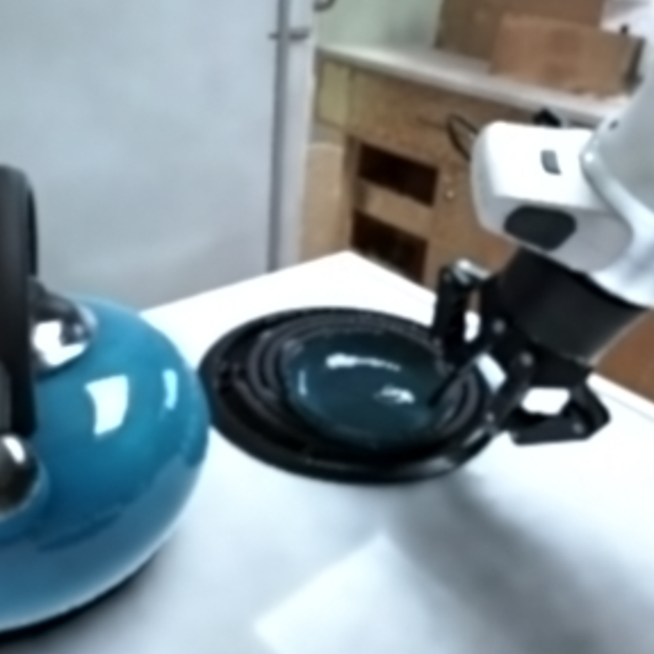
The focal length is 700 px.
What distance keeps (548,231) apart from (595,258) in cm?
2.6

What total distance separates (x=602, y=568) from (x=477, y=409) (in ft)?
0.552

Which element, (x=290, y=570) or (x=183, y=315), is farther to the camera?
(x=183, y=315)

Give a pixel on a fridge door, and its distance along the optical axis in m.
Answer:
(297, 167), 0.979 m

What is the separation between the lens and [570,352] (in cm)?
36.7

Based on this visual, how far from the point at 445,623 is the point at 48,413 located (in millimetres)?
226

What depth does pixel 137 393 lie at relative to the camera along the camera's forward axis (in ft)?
1.141

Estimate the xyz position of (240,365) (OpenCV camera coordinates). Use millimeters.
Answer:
(-71, 29, 590)

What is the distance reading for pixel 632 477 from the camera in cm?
48.9

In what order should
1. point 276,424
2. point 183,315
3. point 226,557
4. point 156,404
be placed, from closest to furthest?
point 156,404 < point 226,557 < point 276,424 < point 183,315

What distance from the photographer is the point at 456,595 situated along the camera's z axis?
15.53 inches

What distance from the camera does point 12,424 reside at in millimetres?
299

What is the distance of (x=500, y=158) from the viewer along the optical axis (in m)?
0.322

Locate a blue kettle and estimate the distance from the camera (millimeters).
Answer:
(14, 472), 263 millimeters

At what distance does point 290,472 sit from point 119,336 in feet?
0.504

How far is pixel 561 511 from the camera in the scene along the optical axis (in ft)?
1.495

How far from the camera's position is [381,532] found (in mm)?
431

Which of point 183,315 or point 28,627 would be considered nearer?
point 28,627

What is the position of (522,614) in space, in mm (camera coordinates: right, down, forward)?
(106, 153, 387)
